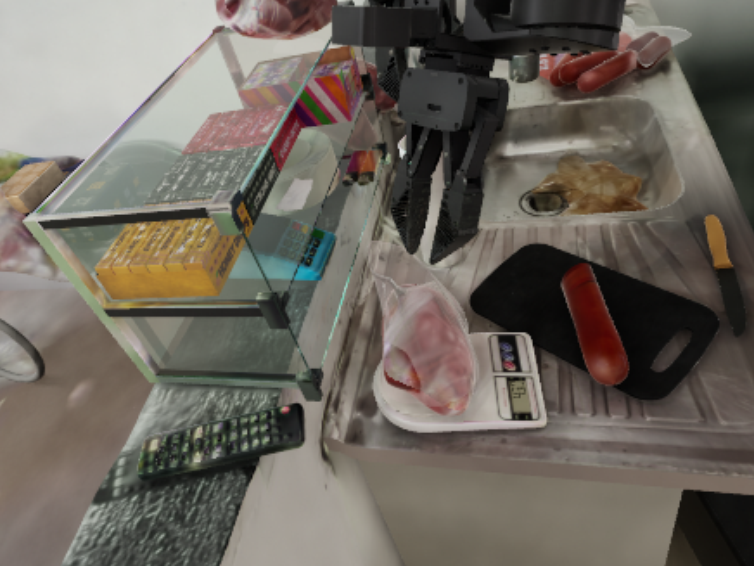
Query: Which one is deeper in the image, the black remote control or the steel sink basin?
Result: The steel sink basin.
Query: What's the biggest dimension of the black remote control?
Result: 16.8 cm.
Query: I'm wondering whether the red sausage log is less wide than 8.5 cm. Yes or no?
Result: Yes.
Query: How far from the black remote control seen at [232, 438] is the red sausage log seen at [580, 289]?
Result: 47.7 cm.
